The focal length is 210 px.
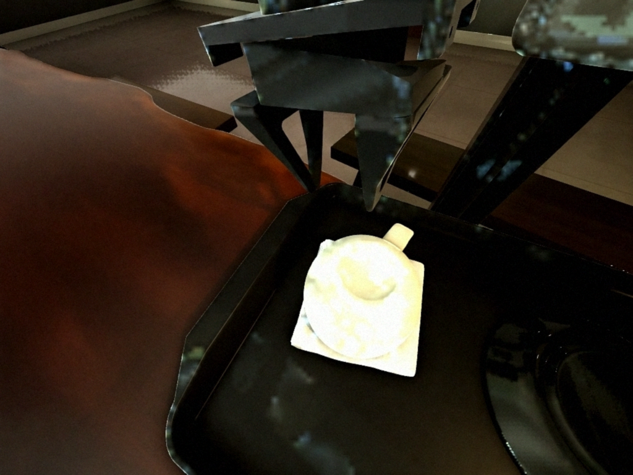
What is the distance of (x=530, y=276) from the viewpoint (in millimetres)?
217

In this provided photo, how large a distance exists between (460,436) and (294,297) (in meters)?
0.170

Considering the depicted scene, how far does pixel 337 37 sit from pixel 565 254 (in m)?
0.292

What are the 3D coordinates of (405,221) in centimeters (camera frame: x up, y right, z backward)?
(2.0, 11.3, -26.1)

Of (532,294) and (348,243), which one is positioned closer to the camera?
(348,243)

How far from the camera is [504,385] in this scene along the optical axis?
0.536ft

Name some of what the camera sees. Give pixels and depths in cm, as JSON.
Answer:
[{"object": "white cup", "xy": [352, 278], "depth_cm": 14.5}]

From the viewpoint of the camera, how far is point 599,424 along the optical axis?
141 millimetres

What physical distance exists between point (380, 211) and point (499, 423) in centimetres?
21.6

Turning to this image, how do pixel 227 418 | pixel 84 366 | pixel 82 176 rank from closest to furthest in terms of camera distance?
pixel 227 418 → pixel 84 366 → pixel 82 176

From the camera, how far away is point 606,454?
0.438 ft

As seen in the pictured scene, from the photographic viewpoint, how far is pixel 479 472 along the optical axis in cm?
14.6

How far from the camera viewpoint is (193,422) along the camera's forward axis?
0.167m

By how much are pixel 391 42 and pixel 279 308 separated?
213mm

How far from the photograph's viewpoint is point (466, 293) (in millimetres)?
211

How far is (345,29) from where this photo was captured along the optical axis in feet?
0.201

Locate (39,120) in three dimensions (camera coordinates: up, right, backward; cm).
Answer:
(25.5, -60.6, -45.2)

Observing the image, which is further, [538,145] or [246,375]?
[538,145]
